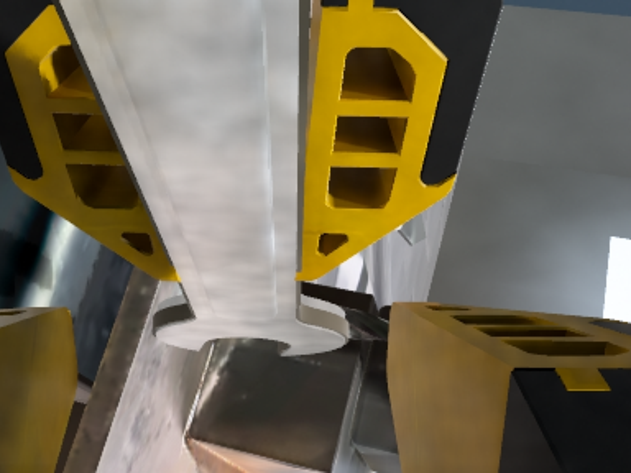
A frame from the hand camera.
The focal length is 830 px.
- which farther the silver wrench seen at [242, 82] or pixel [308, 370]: pixel [308, 370]
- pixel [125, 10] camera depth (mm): 71
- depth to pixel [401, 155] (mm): 138
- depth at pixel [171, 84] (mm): 84
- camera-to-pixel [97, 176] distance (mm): 155
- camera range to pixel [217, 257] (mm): 144
